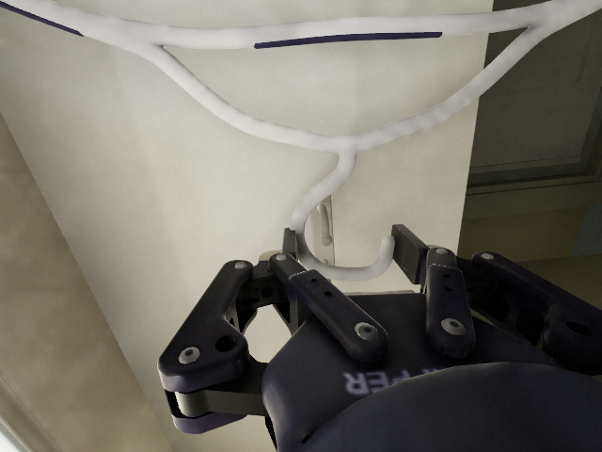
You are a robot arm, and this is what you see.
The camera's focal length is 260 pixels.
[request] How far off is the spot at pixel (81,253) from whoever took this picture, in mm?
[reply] 215 mm
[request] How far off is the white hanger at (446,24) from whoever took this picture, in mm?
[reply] 121 mm
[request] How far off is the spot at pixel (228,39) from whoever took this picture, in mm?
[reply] 119 mm
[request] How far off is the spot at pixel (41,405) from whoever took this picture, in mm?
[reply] 179 mm
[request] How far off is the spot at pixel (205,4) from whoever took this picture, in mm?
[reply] 154 mm
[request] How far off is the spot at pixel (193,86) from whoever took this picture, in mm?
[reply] 125 mm
